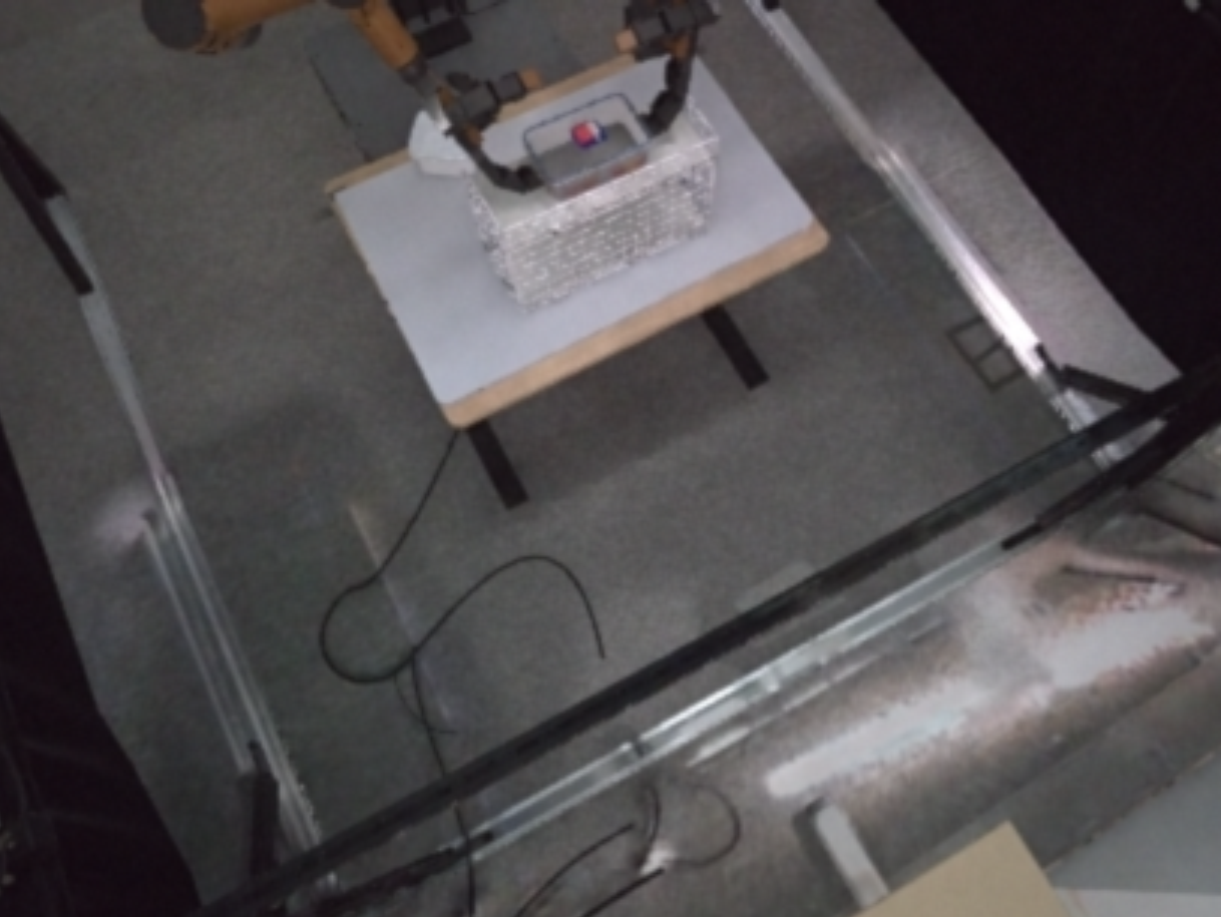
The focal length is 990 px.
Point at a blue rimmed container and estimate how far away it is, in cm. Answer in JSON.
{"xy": [557, 151], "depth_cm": 159.3}
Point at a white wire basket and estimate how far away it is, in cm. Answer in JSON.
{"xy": [542, 226], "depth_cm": 162.4}
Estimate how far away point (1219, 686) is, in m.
2.21
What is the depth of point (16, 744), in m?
1.15
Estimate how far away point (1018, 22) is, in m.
2.40
